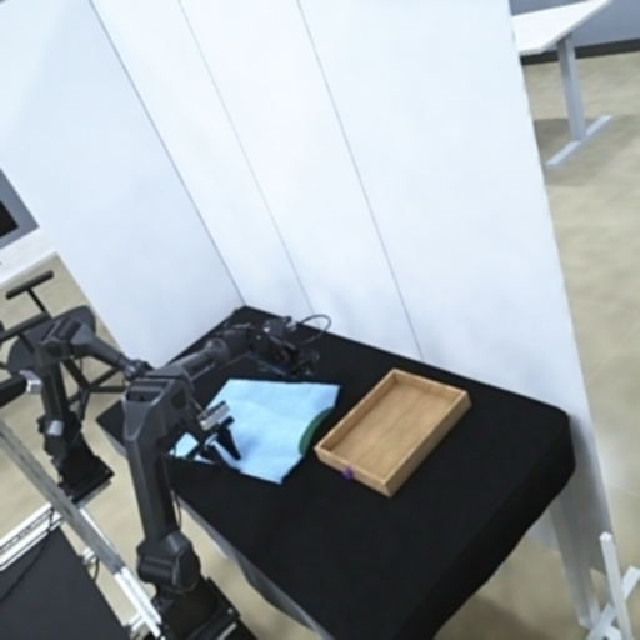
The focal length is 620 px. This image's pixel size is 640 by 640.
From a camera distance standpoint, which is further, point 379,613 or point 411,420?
point 411,420

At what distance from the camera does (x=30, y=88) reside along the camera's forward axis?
5.248 feet

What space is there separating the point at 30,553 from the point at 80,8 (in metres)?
1.36

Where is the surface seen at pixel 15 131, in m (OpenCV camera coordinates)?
(-0.782, -0.484, 1.603)

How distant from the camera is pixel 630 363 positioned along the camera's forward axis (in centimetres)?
224.9

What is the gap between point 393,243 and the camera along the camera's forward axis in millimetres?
1309

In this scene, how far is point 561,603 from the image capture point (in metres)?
1.65

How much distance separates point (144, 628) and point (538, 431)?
0.86 meters

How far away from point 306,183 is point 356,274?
0.24 meters

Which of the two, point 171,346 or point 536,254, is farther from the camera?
point 171,346

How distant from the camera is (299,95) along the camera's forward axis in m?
1.25

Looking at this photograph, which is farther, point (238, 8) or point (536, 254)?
point (238, 8)

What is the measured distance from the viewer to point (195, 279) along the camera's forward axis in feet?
6.54

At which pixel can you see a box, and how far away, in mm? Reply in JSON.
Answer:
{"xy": [391, 446], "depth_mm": 1304}

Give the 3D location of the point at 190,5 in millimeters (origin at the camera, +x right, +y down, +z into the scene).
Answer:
(-279, -679, 1347)

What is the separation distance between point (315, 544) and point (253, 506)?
0.20 metres

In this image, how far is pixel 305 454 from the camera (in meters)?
1.38

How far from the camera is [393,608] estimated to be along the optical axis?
3.321ft
